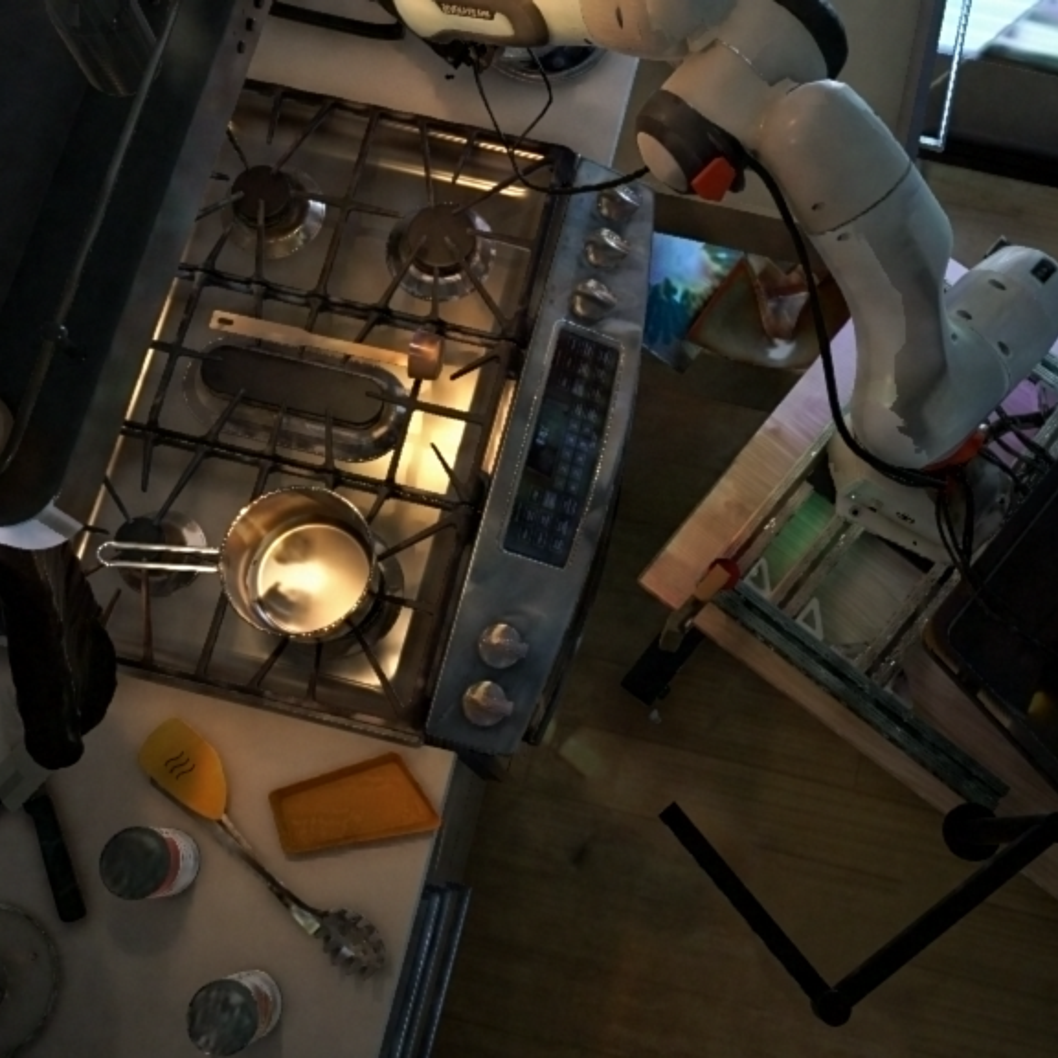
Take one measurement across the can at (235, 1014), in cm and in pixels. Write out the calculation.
Actual size ≈ 7.2 cm
Endpoints: (218, 979), (250, 1042)
Apparent size = √((250 − 218)² + (1042 − 979)²) = 71 px
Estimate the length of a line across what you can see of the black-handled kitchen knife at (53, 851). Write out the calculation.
Actual size ≈ 15.6 cm
Endpoints: (34, 791), (76, 921)
Apparent size = √((76 − 34)² + (921 − 791)²) = 137 px
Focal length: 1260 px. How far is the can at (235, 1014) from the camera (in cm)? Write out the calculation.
Depth = focal length × actual size / apparent size = 1260 × 7.2 / 71 = 127.8 cm
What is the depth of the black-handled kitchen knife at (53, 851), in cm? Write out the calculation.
Depth = focal length × actual size / apparent size = 1260 × 15.6 / 137 = 143.5 cm
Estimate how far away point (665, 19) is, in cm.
111.5
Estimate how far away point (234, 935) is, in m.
1.421
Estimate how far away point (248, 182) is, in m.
1.643
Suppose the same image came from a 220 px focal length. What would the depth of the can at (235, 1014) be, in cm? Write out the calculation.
Depth = focal length × actual size / apparent size = 220 × 7.2 / 71 = 22.3 cm
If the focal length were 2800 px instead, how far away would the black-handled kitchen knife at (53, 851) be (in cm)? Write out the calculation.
Depth = focal length × actual size / apparent size = 2800 × 15.6 / 137 = 318.8 cm
